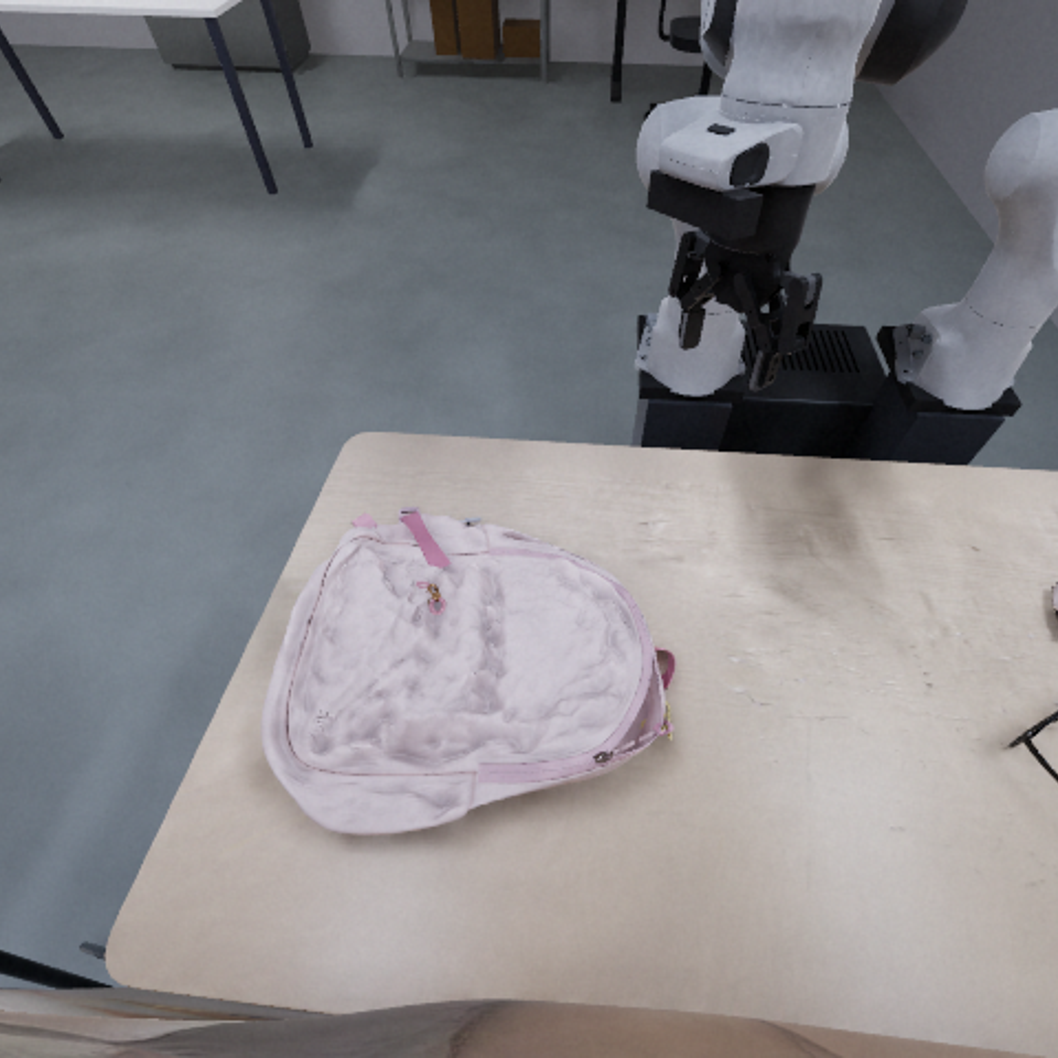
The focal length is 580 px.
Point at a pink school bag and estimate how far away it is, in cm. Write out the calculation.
Pixel: (468, 686)
Endpoints: (262, 713), (632, 597)
Apparent span = √((632 - 262)² + (713 - 597)²) = 388 px
Physical span ≈ 40.8 cm
Distance = focal length × physical span / apparent span = 580 × 40.8 / 388 = 61.0 cm
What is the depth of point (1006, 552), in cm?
79.5
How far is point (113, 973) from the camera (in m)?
0.52
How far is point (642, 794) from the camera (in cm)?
60.7
